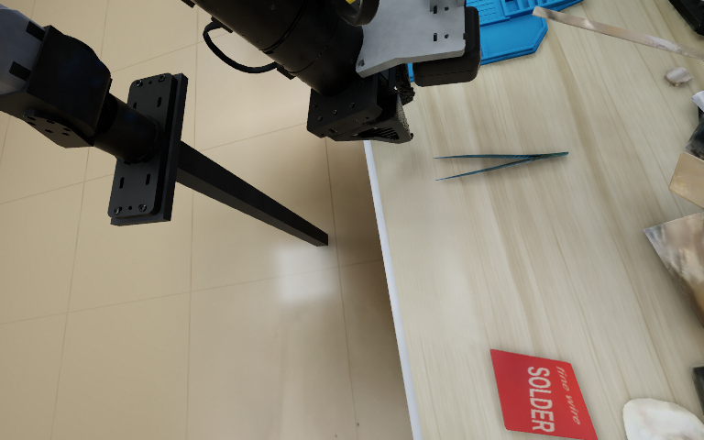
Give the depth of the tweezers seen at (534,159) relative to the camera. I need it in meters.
0.292 metres
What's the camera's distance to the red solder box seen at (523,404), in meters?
0.248 metres
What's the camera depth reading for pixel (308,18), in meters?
0.177 metres
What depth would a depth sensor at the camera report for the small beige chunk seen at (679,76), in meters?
0.284 metres
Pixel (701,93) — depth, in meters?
0.261 metres
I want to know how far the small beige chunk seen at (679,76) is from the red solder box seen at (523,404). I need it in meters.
0.332 metres
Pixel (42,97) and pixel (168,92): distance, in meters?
0.167 metres
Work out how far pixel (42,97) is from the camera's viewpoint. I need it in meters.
0.251 metres
